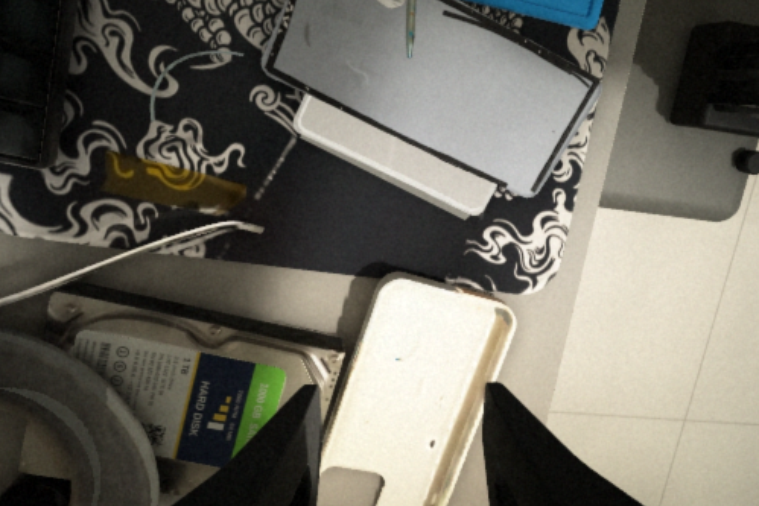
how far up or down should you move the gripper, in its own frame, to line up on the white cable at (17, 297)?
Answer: The up/down move of the end effector in its own frame that lines it up with the white cable at (17, 297) is 6.3 cm down.
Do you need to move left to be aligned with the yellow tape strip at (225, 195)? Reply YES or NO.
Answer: YES
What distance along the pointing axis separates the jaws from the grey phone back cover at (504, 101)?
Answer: Depth-wise, along the approach, the grey phone back cover at (504, 101) lies in front of the fingers by 19.9 cm.
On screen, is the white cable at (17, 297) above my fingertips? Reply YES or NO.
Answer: YES.
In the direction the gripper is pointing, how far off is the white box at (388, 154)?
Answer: Along the gripper's pointing direction, the white box at (388, 154) lies ahead of the fingertips by 19.0 cm.
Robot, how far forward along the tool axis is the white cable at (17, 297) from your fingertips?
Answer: Moving straight along its axis, the tool tip reaches the level of the white cable at (17, 297) after 14.5 cm.
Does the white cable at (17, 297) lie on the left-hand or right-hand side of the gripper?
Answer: The lateral correction needed for the white cable at (17, 297) is to the left.
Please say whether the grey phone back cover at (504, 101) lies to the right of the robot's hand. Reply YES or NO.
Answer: YES
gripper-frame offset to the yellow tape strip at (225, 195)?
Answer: The TCP reaches the yellow tape strip at (225, 195) after a tool-frame translation of 8.9 cm to the left, 2.8 cm down and 18.5 cm forward.
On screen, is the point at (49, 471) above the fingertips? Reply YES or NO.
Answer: NO.
